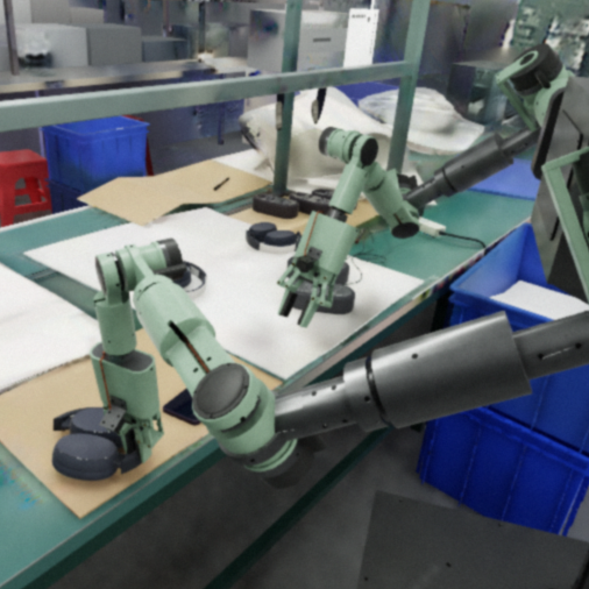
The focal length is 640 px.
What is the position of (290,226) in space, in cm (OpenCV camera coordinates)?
(-1.4, -22.3, 211.0)

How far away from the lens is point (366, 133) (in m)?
2.490

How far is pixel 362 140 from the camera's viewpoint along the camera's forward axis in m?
1.170

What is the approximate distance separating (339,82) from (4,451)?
3.846 feet

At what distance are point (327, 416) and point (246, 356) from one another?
30.98 inches

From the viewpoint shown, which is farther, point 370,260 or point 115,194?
point 115,194

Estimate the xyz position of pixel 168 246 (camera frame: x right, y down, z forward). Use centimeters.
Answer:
(-16.4, -6.3, 82.7)

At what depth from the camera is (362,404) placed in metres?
0.561

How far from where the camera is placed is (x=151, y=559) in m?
1.739

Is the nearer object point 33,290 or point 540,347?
point 540,347

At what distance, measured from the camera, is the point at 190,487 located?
2.002m

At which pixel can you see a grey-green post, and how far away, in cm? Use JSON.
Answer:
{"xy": [418, 23], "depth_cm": 191.0}

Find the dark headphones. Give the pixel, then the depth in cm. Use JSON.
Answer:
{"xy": [85, 463], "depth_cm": 95.7}

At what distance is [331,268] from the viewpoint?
117.2 centimetres

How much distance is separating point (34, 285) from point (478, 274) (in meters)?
1.264

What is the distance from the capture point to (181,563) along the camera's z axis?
5.693ft

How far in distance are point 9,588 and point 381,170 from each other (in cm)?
94.5

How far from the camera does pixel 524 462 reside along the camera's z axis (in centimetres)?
184.6

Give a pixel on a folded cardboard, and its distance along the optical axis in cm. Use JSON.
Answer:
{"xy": [122, 194], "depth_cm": 215.6}

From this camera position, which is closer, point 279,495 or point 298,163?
point 279,495
